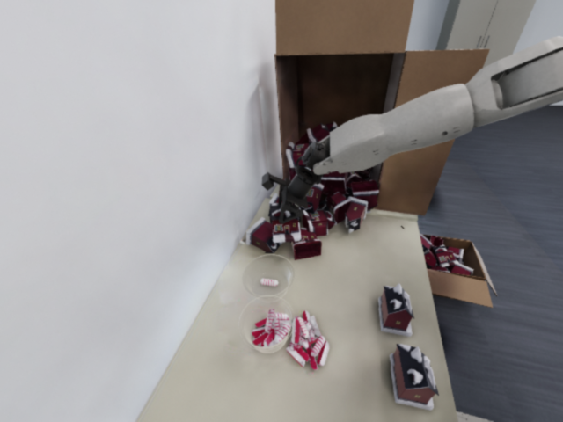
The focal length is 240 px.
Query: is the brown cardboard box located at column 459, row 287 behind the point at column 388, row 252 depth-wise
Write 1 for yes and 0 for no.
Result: 1
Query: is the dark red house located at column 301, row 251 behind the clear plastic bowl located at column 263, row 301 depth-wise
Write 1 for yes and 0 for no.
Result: 1
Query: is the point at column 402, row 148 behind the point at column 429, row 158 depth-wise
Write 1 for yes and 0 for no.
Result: 0
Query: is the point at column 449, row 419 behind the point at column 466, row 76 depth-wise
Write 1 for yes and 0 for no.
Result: 0
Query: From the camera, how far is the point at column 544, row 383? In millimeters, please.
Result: 1032 millimetres
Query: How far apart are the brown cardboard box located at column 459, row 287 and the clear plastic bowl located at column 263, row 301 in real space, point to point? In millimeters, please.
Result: 1142 millimetres
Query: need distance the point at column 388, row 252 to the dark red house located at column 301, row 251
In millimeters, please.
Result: 283 millimetres
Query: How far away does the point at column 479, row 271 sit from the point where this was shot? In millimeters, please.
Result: 1282 millimetres
